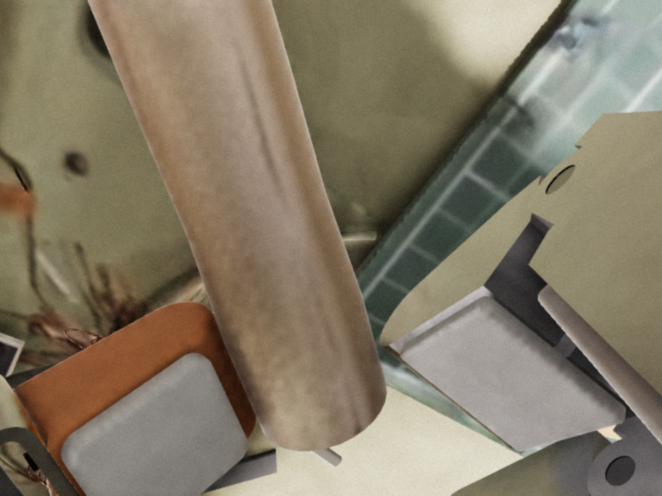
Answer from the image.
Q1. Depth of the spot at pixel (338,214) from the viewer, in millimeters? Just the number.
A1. 157

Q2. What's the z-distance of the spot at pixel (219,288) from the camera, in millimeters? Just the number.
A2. 84

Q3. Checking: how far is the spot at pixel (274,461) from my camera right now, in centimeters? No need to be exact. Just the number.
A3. 19

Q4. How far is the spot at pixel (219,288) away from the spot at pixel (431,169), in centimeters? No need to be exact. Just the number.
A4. 9

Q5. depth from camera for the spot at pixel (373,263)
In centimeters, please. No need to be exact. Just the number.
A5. 16

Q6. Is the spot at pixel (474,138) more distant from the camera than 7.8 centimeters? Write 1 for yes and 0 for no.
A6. 1

